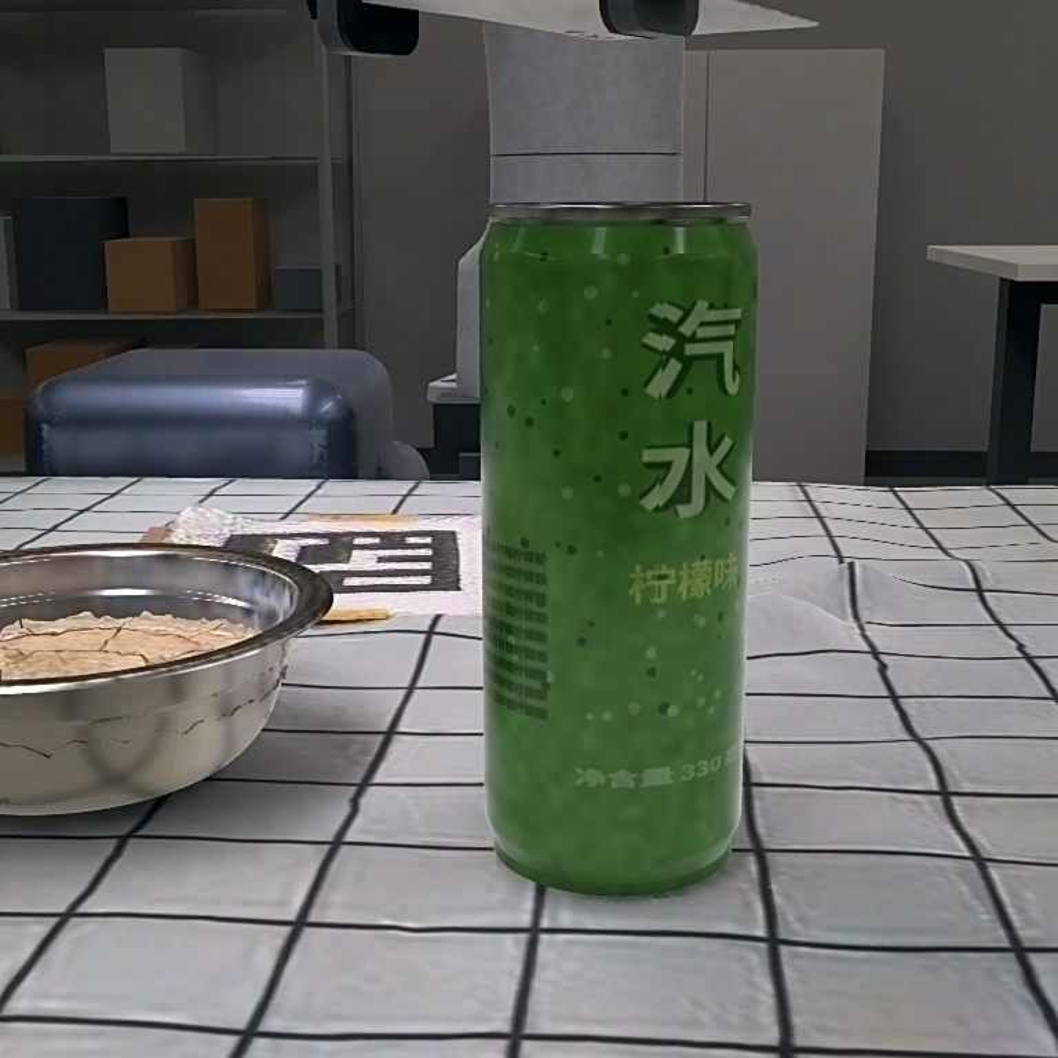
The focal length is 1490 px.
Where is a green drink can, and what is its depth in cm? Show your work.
Pixel: (628, 701)
Opposite edges: (618, 201), (618, 895)
Apparent size = 895 - 201 = 694 px
Physical size ~ 13.8 cm
Depth = focal length * physical size / apparent size = 1490 * 13.8 / 694 = 29.6 cm
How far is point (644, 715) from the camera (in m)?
0.294
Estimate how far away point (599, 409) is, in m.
0.280
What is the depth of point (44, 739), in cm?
32.8
